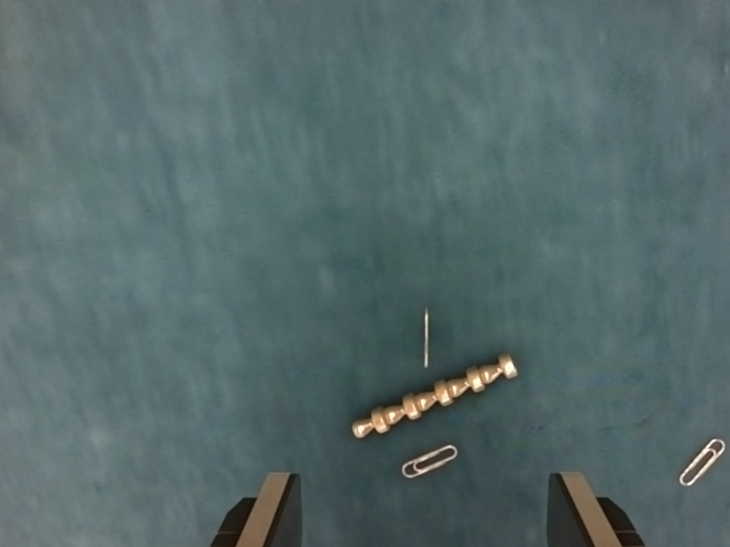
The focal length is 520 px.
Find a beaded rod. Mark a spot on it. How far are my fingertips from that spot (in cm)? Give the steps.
Where the fingertips would meet: pixel (425, 511), depth ≈ 12.2 cm
Beaded rod: pixel (487, 374), depth ≈ 23.2 cm
Forward = object depth − fingertip depth = 23.2 − 12.2 = 11.0 cm
Right of the fingertips ≈ 3.1 cm
Down from the fingertips ≈ 0.0 cm
Distance = √(forward² + right² + down²) = √(11.0² + 3.1² + 0.0²) = 11.4 cm
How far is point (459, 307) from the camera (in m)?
0.24
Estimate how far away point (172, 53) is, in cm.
22.2
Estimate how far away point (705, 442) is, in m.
0.25
